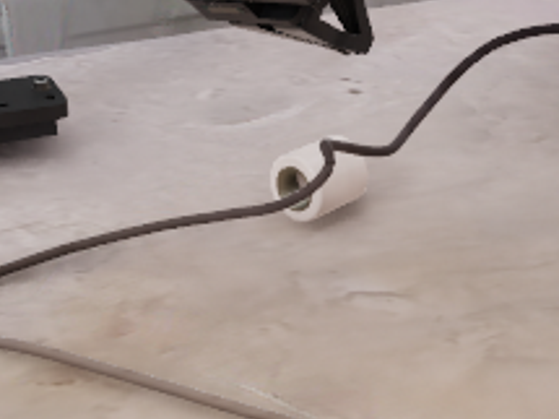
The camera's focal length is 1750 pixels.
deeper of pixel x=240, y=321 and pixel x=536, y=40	pixel x=536, y=40
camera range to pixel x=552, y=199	105.8 centimetres
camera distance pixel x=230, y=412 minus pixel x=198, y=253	-17.8 centimetres
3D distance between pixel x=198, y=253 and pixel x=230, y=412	19.2 centimetres
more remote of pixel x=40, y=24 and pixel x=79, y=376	pixel x=40, y=24
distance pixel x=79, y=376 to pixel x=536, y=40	60.9 centimetres
